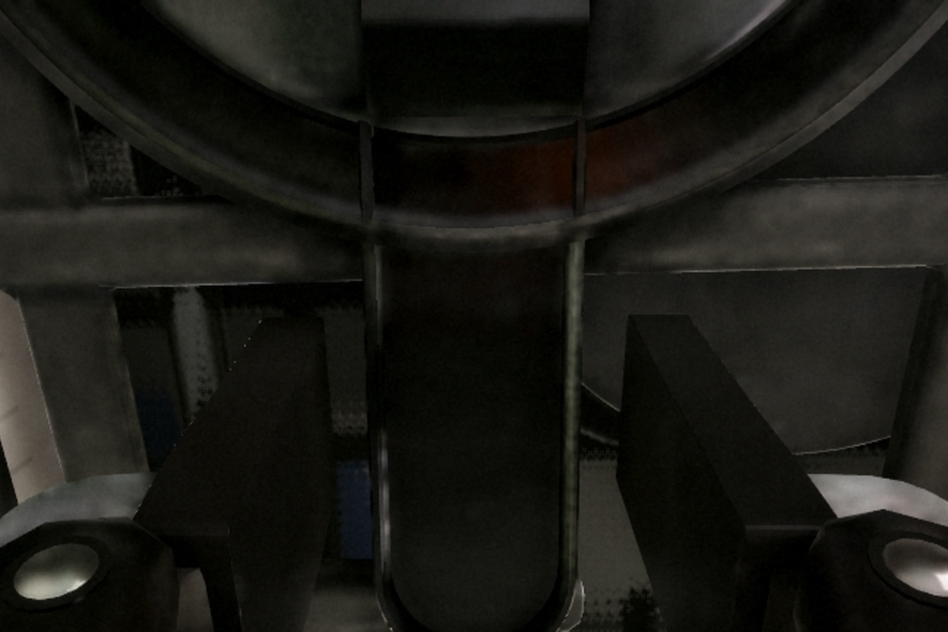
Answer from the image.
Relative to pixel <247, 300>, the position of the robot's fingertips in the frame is lower.
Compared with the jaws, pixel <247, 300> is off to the left.
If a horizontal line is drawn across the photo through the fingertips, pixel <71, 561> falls below it.
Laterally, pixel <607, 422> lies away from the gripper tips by 1 inch to the right.
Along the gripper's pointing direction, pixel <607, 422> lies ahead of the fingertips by 2 inches.
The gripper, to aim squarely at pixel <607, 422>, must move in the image down.
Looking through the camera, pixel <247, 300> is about 6 inches away.
